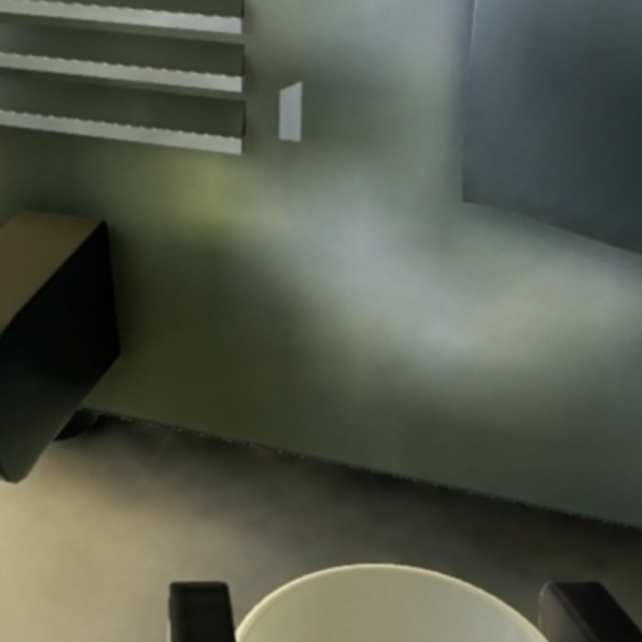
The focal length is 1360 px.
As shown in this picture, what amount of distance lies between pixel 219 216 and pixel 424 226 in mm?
31

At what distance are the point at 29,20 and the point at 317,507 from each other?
0.327 feet

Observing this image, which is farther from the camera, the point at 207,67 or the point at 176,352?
the point at 176,352

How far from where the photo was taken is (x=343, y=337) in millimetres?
203

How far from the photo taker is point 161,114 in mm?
191

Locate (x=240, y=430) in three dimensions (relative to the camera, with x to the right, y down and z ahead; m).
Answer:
(-0.013, 0.017, 0.218)

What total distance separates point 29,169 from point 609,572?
11.4 centimetres

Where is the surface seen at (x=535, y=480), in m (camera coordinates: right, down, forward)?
(0.031, 0.023, 0.206)

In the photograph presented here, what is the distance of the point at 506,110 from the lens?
169 millimetres

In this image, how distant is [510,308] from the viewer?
192 millimetres

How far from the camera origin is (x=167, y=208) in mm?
200

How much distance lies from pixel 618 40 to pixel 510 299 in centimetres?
4.8

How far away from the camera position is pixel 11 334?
0.18 meters

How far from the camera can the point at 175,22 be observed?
7.18 inches

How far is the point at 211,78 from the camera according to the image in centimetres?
18.5

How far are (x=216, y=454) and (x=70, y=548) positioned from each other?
0.04 meters

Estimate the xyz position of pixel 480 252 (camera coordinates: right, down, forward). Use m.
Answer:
(0.022, -0.009, 0.189)

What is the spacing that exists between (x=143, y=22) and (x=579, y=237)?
0.216ft

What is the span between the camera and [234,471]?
0.817 feet
